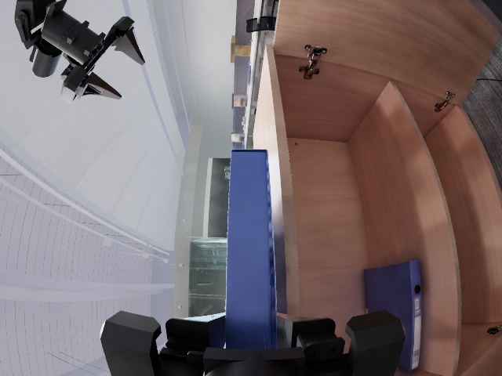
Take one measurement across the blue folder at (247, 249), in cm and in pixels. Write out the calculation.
Physical size ≈ 4.0 cm
Edges: (226, 249), (274, 249)
Size in the image = 274 - 226 = 48 px
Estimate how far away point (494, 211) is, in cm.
40.1
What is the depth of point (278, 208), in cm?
33.4
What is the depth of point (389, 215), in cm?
57.9
